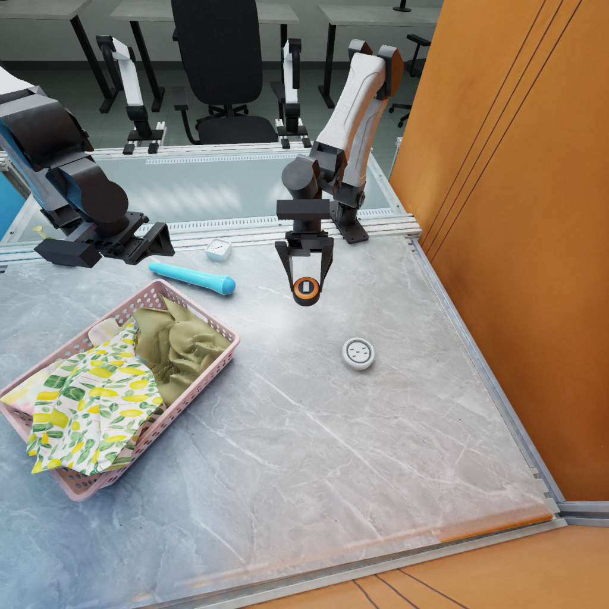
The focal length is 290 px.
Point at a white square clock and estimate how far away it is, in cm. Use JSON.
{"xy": [213, 249], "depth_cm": 78.9}
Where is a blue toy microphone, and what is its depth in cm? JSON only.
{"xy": [220, 281], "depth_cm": 69.1}
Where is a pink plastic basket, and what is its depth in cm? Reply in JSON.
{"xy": [68, 484], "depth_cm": 41.7}
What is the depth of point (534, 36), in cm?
50.0
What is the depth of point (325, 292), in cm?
74.6
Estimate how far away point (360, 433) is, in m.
0.551
